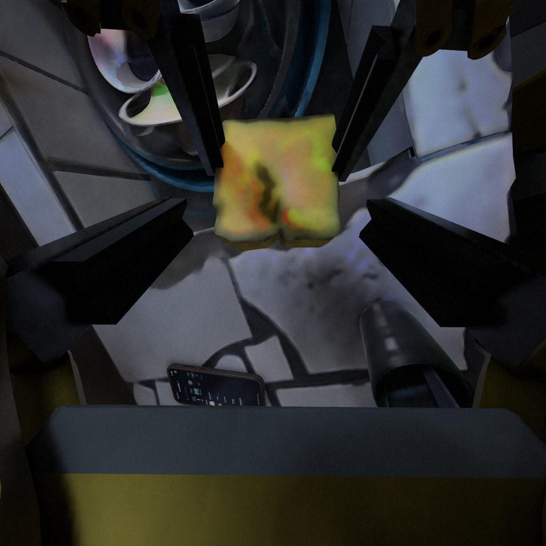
For a straight-on approach to the yellow sponge, shift the end effector 3 millimeters to the right and 16 millimeters up.
For a straight-on approach to the point at 274,46, shift the end effector 2 millimeters to the left and 169 millimeters up.
For a straight-on approach to the point at 383,319, shift the end effector 108 millimeters to the right and 116 millimeters down.
For a straight-on approach to the point at 226,370, shift the end effector 78 millimeters to the left and 279 millimeters down.
Only counting the approach direction, the yellow sponge is forward of the fingertip plane by 27 millimeters.
The forward offset of the point at 383,319 from the gripper's fingertips along the gripper's axis is 30 millimeters.
